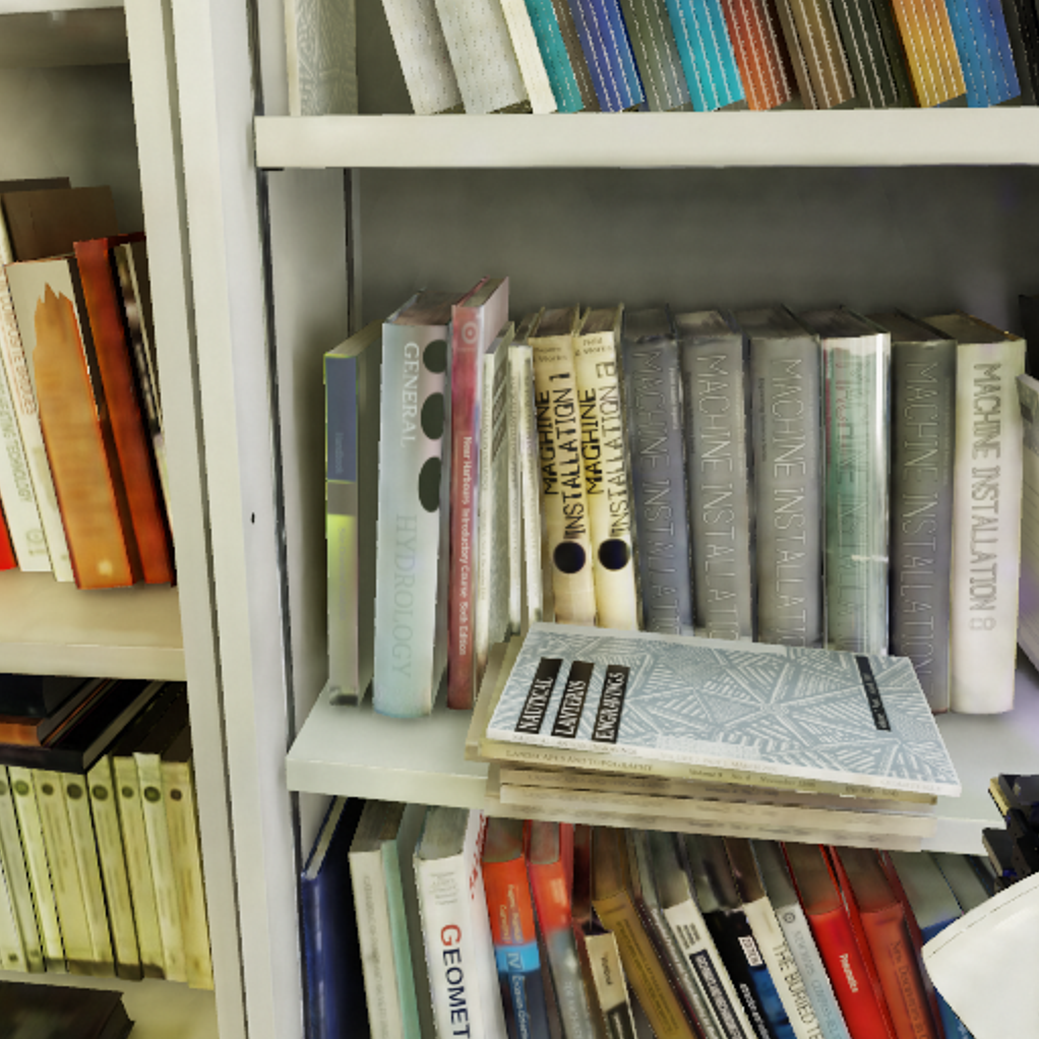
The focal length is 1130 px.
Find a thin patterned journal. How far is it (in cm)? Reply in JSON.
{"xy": [789, 712], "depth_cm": 65.7}
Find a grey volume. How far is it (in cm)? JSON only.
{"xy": [663, 578], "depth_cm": 78.1}
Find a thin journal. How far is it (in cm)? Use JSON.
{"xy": [531, 751], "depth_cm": 62.8}
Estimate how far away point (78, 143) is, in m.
0.923
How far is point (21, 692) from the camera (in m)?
0.803
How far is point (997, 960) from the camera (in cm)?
35.9
